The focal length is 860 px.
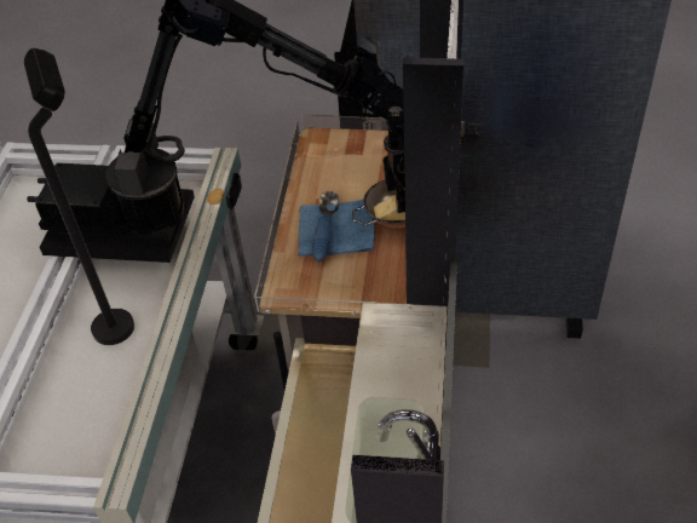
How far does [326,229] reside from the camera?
122.4 cm

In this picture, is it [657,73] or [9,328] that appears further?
[657,73]

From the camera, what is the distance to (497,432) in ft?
5.223

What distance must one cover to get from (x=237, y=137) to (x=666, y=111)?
43.85 inches

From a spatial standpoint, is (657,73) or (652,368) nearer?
(652,368)

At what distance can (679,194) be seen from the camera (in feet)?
6.569

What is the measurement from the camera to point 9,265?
51.82 inches

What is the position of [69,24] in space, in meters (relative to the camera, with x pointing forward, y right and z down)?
(2.672, -0.851, -0.722)

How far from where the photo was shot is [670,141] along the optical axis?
2136 millimetres

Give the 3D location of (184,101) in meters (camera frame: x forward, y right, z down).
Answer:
(2.366, -0.445, -0.436)

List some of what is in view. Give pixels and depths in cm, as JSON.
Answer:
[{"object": "cabinet", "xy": [275, 458], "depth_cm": 108.7}, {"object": "spoon", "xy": [320, 240], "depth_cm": 121.0}]

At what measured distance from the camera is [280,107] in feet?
7.623

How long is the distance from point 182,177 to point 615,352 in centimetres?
90.7

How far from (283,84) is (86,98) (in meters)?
0.541

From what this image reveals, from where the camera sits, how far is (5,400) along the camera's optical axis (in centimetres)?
109.7

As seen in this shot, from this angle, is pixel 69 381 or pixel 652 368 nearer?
pixel 69 381

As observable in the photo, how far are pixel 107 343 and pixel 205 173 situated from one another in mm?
355

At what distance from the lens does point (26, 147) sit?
57.09 inches
